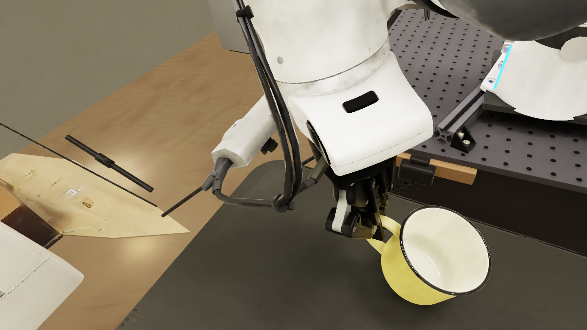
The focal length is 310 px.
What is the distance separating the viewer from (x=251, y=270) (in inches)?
17.93

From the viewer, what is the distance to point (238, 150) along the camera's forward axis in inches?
9.93

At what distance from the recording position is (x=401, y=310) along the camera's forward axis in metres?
0.388

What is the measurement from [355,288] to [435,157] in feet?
0.843

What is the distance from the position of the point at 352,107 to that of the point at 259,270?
13.29 inches

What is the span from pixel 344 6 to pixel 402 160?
40.6 centimetres

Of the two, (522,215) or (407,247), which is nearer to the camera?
(407,247)

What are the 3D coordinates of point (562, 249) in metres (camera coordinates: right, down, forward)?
(0.361, 0.113, 0.415)

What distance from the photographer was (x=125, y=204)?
1.650 metres

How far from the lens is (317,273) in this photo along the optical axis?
43.8cm

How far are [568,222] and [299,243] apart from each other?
0.500 metres

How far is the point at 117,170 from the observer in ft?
4.561

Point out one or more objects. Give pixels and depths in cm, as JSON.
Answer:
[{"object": "yellow cup", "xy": [418, 260], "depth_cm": 39.5}]

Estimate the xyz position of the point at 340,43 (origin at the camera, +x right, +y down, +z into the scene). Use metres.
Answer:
(0.027, -0.072, 0.183)

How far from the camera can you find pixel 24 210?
1389 millimetres

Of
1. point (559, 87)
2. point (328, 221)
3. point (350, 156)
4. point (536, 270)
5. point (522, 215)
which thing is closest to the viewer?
point (350, 156)

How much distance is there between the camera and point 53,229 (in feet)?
4.974

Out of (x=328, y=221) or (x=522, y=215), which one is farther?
(x=522, y=215)
